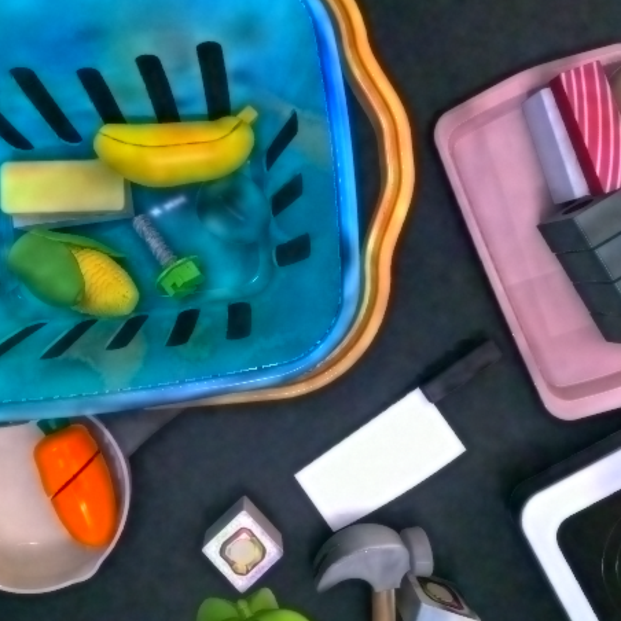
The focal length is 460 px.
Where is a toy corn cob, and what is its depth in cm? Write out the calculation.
Pixel: (58, 286)
Edges: (28, 290), (84, 237)
Span in the image = √((84 − 28)² + (290 − 237)²) = 77 px
True span ≈ 4.5 cm
Distance = focal length × true span ÷ span in the image = 460 × 4.5 ÷ 77 = 26.9 cm
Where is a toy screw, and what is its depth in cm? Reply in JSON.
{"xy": [172, 279], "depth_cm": 28.4}
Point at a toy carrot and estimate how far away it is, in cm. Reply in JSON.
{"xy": [51, 460], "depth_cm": 27.3}
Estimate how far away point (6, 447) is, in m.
0.308
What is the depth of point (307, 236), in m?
0.315
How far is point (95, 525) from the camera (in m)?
0.276
